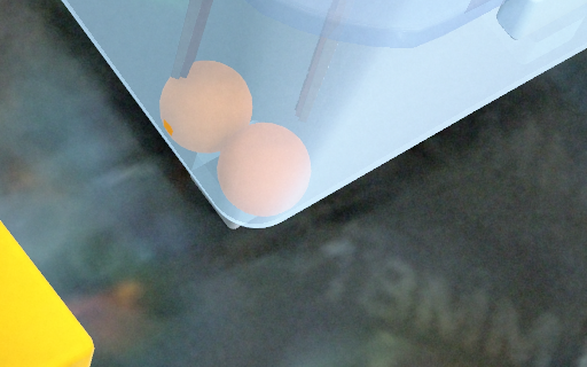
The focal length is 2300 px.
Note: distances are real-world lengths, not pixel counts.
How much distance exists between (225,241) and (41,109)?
10.2 centimetres

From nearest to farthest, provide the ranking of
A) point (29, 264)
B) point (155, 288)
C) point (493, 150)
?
1. point (29, 264)
2. point (155, 288)
3. point (493, 150)

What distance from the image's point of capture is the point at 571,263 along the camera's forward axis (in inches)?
40.78

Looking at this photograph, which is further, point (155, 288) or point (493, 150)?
point (493, 150)

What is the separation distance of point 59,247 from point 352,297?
129 mm

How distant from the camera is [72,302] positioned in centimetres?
97.8

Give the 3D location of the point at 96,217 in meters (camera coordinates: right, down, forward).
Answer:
(-0.085, 0.015, 1.001)

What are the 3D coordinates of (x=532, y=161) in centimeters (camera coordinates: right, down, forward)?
(11.0, -1.0, 106.0)

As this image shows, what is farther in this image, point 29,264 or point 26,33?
point 26,33

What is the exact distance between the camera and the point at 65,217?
998mm

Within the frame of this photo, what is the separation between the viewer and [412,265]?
3.344 ft

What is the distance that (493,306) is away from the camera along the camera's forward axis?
3.335 feet

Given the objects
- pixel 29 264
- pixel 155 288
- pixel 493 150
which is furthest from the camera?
pixel 493 150

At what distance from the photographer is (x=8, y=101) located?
40.23 inches

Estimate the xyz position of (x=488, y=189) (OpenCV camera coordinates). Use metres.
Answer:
(0.089, 0.003, 1.047)

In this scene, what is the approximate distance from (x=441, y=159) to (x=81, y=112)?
16.5cm

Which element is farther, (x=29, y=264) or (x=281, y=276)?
(x=281, y=276)

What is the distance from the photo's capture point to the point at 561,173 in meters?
1.059

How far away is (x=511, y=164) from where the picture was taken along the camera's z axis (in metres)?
1.057

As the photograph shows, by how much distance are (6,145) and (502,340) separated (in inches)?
9.20

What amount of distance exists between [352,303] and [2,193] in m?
0.159

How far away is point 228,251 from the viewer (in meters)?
1.005

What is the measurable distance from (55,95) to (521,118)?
0.216 meters
